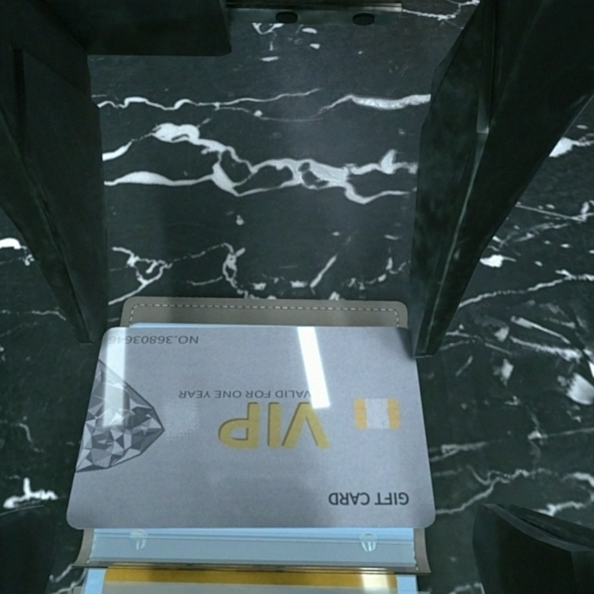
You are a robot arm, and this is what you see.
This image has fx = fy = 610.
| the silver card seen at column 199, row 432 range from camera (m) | 0.153 |
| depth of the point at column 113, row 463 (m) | 0.149 |
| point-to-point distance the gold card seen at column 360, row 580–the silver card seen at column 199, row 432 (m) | 0.070 |
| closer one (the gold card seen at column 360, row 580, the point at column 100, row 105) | gold card seen at column 360, row 580 |
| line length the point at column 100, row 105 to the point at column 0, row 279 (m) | 0.097 |
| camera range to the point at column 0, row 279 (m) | 0.237 |
